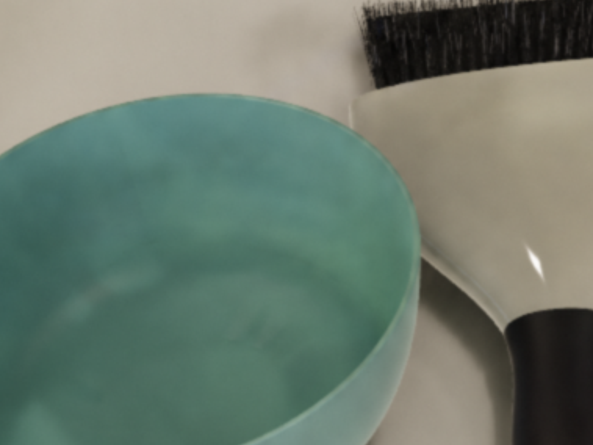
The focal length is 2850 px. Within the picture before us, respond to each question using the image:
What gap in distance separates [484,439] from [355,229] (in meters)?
0.09

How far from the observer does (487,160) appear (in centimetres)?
96.4

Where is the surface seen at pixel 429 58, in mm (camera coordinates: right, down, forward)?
(48, -59, 1025)

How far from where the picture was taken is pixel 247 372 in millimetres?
957

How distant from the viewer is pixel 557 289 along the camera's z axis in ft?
3.00

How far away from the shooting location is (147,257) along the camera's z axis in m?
0.99

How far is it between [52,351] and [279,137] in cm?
10.7

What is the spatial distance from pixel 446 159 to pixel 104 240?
0.12 m

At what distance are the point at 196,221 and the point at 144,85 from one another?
0.11 m

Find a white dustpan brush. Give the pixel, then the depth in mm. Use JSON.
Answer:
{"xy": [549, 191], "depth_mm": 947}

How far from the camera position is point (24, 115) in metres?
1.08

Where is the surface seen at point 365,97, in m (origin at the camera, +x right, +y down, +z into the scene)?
(0.024, -0.044, 1.013)

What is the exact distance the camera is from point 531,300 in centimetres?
91.5

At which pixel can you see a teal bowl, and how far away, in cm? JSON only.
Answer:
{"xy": [69, 367], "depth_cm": 96.7}

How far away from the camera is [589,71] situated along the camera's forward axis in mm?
993

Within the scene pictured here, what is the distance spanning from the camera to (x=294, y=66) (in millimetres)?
1070
